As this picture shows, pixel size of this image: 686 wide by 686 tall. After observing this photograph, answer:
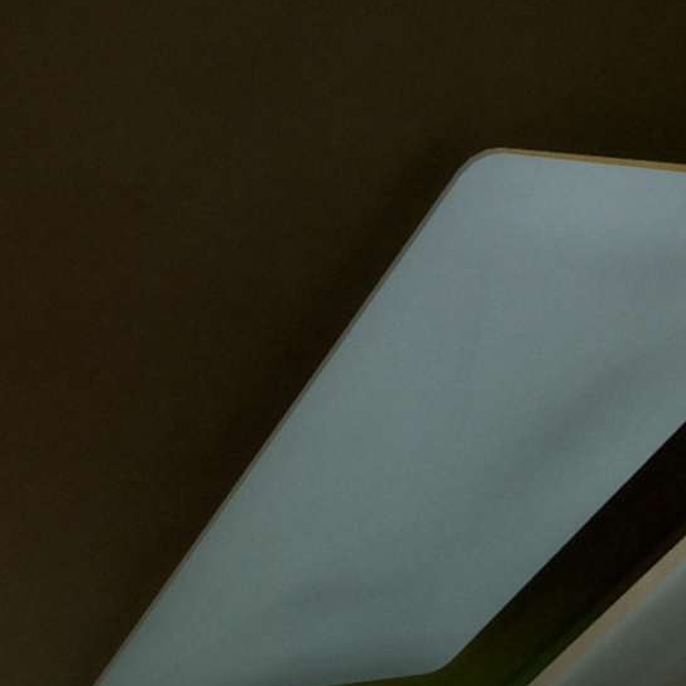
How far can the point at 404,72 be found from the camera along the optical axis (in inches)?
5.73

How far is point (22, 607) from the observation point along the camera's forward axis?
0.200 meters

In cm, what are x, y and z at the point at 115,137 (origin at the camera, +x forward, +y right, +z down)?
(13.7, -2.0, -1.8)

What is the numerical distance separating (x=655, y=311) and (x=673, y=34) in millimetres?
50

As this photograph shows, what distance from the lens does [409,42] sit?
0.142 metres

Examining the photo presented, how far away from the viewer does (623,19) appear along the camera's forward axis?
0.152m

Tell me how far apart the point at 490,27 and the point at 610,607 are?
165mm

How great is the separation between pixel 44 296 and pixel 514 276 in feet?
0.187

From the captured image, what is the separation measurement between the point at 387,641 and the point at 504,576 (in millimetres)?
22

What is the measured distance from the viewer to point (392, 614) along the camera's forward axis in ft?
0.805

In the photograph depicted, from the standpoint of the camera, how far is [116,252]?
5.91 inches

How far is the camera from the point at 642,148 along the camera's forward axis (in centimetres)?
17.1

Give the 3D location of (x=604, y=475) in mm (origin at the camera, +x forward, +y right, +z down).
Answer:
(233, 39, 20)

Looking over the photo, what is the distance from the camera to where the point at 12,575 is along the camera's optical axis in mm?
193

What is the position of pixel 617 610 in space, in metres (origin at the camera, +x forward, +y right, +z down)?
(0.285, 0.050, 0.049)

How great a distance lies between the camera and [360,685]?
270mm
